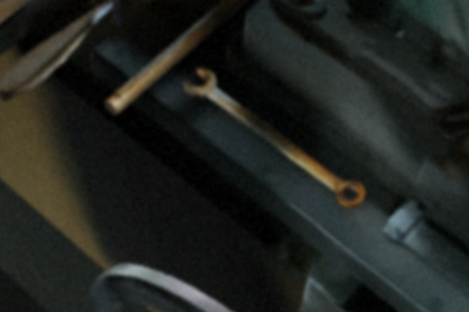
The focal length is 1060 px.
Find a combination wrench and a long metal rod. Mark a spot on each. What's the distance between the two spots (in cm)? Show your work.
Combination wrench: pixel (312, 167), depth ≈ 73.1 cm
Long metal rod: pixel (167, 59), depth ≈ 77.2 cm
Difference across the image ≈ 12.7 cm
Depth difference = 77.2 - 73.1 = 4.1 cm
Distance = √(difference across the image² + depth difference²) = √(12.7² + 4.1²) = 13.3 cm
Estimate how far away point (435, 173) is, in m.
0.685
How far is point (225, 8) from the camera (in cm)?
80.5
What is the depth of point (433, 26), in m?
0.710
